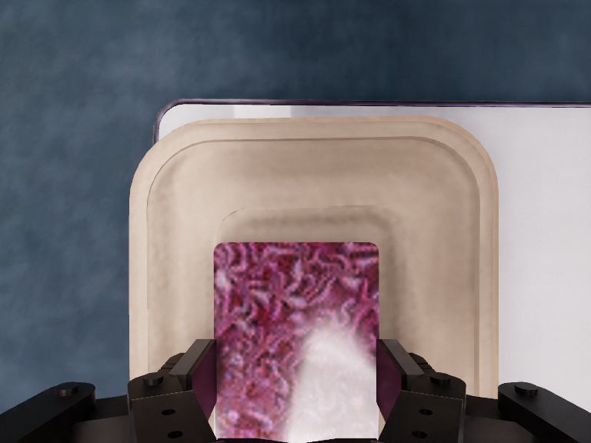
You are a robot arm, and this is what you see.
**i need the depth for the point at (x=422, y=330)
Use a full sentence.**
The camera sees the point at (x=422, y=330) at a depth of 16.1 cm.

**i need the depth for the point at (x=535, y=192)
Use a full sentence.**
The camera sees the point at (x=535, y=192) at a depth of 20.5 cm.

**i need the depth for the point at (x=388, y=233)
Use a full sentence.**
The camera sees the point at (x=388, y=233) at a depth of 16.2 cm.

**i need the depth for the point at (x=559, y=364)
Use a full sentence.**
The camera sees the point at (x=559, y=364) at a depth of 20.6 cm.

**i need the depth for the point at (x=566, y=437)
Use a full sentence.**
The camera sees the point at (x=566, y=437) at a depth of 8.3 cm.

**i need the depth for the point at (x=241, y=314)
Use a full sentence.**
The camera sees the point at (x=241, y=314) at a depth of 15.2 cm.

**Estimate depth: the point at (x=516, y=417). Use a full sentence.**
From the look of it, the point at (x=516, y=417) is 9.7 cm from the camera.

**I'm wondering how far the point at (x=566, y=437) is from the point at (x=241, y=314). Use a full sentence.**
Between the point at (x=241, y=314) and the point at (x=566, y=437), the distance is 9.8 cm.

